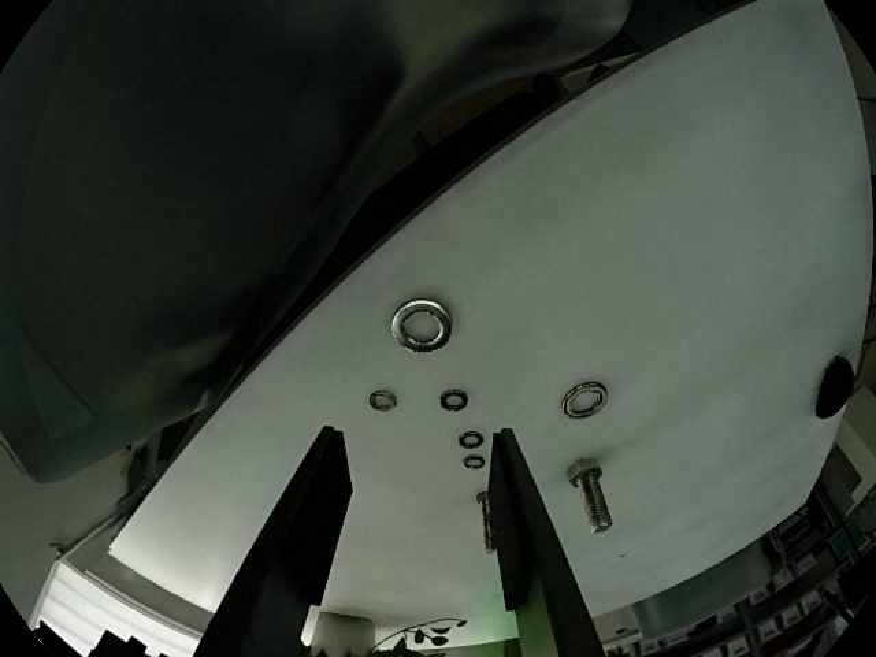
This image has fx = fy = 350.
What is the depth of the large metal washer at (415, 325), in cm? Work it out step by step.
True size ~ 3.6 cm
Opposite edges: (391, 325), (453, 325)
Size in the image = 453 - 391 = 62 px
Distance from the camera = focal length * true size / size in the image = 350 * 3.6 / 62 = 20.3 cm
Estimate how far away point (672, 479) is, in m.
0.310
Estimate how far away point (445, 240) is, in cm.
18.0
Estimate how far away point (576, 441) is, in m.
0.263
